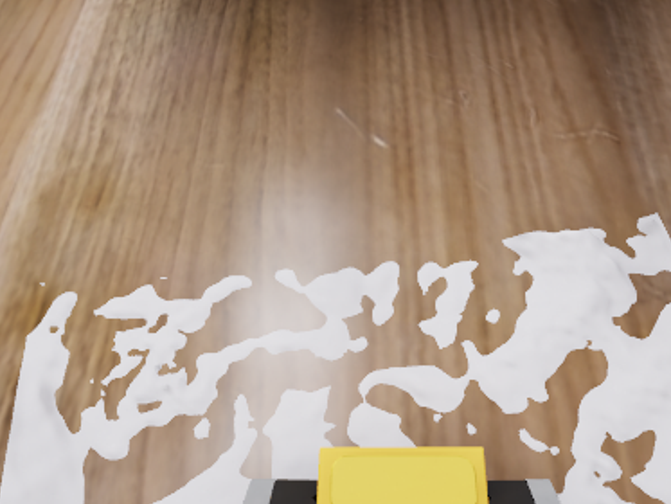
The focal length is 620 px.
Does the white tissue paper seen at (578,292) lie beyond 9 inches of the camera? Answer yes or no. no
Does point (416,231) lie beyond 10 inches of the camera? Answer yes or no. no
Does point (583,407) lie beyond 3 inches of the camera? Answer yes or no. yes
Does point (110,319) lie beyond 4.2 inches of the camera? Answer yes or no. yes
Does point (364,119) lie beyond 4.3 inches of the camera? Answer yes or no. yes
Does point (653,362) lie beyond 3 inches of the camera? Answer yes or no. yes
